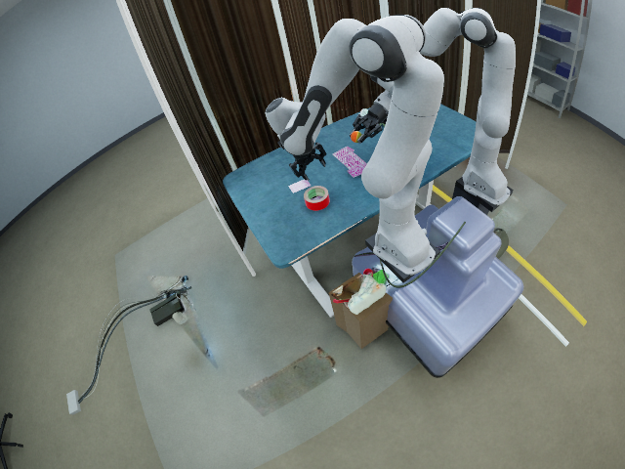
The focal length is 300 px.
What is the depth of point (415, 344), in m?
1.217
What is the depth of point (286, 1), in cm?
123.6
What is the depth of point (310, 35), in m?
1.579
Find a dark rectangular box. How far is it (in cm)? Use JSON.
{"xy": [166, 312], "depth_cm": 179.5}
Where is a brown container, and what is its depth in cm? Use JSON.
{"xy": [364, 310], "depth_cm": 123.2}
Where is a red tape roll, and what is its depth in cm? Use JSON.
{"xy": [308, 192], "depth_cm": 119.9}
